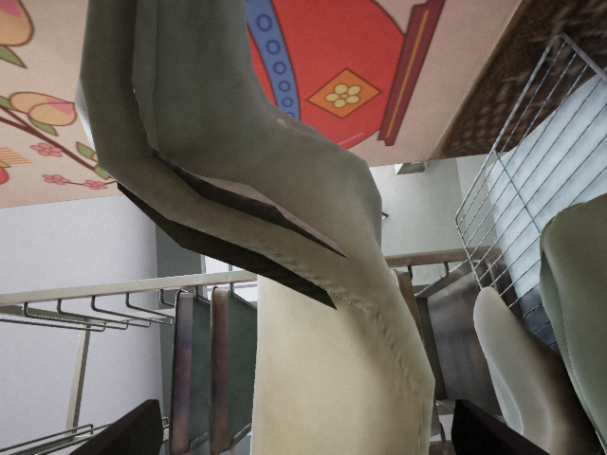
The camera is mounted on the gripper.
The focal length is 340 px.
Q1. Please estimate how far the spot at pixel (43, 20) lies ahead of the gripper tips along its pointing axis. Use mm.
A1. Approx. 298 mm

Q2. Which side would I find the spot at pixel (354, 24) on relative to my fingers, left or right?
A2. Right

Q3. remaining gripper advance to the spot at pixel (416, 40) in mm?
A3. Approx. 360 mm

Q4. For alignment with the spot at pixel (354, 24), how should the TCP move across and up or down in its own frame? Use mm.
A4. Right by 53 mm; up by 181 mm

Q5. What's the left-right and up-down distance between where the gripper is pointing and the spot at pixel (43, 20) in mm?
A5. Left by 254 mm; up by 175 mm

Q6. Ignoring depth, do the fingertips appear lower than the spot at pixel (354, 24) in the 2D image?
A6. Yes

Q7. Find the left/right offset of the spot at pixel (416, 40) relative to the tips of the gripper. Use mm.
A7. Right by 129 mm

